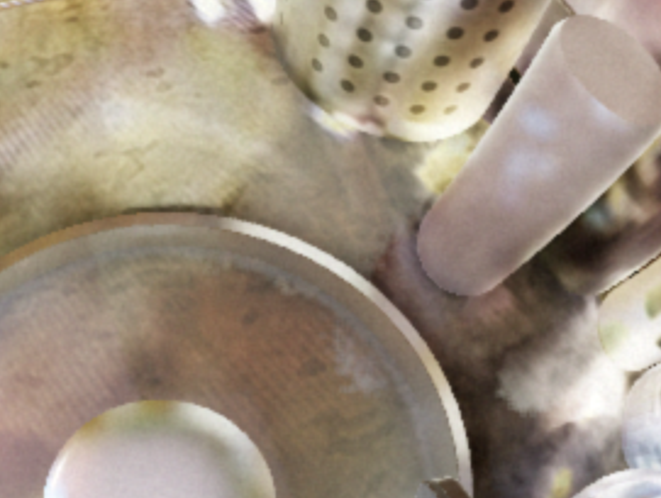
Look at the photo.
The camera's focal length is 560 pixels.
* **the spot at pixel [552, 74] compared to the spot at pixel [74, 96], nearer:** The spot at pixel [552, 74].
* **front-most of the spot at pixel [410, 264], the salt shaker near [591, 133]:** The salt shaker near [591, 133].
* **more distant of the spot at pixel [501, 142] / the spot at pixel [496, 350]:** The spot at pixel [496, 350].
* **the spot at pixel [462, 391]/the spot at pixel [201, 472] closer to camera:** The spot at pixel [201, 472].
